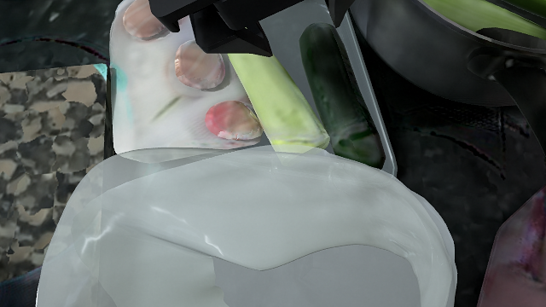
For the dark green whole cucumber at <330, 70> and pixel <250, 41>, whose distance to the camera is larger?
the dark green whole cucumber at <330, 70>

Estimate depth: the pinkish-brown disc at <203, 66>. Measure in centimetres. Round it.
32 cm

I'm wondering how far the dark green whole cucumber at <330, 70> is from the pinkish-brown disc at <203, 66>. Measure in centimetres. Round it.
10 cm

What's the camera's distance to pixel <519, 58>, in centimetres? Round it.
24 cm

What depth does the camera see pixel <472, 188> at, in centimetres? Round it.
31 cm

If you measured straight from pixel <293, 142> to pixel <250, 41> with a ruler, what would you get, in centimetres? Round it.
9 cm

